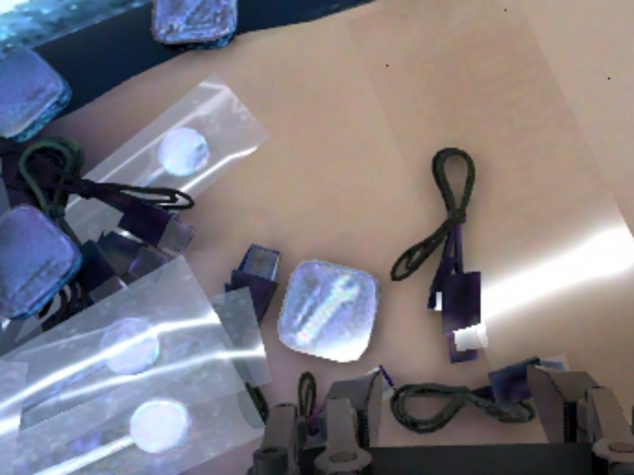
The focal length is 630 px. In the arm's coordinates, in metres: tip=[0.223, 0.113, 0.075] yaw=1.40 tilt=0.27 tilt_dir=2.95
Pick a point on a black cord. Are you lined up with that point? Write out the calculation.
Black cord: at (466, 298)
Spot straight below the gripper: (449, 374)
Gap right in the image ≈ 0.009 m
Gap up in the image ≈ 0.032 m
Image right, in the arm's axes = (cos(yaw), sin(yaw)) = (cos(1.40), sin(1.40)) = (0.170, 0.985)
Image up, in the arm's axes = (-sin(yaw), cos(yaw)) = (-0.985, 0.170)
Move = gap right · image right + gap up · image up = 0.009 · (0.170, 0.985) + 0.032 · (-0.985, 0.170) = (-0.030, 0.014) m
New position = tip + move = (0.223, 0.113) + (-0.030, 0.014) = (0.193, 0.127) m
Distance to move = √((-0.030)² + 0.014²) = 0.033 m
Lined up (within 0.02 m)? 0.033 ≥ 0.02, so no
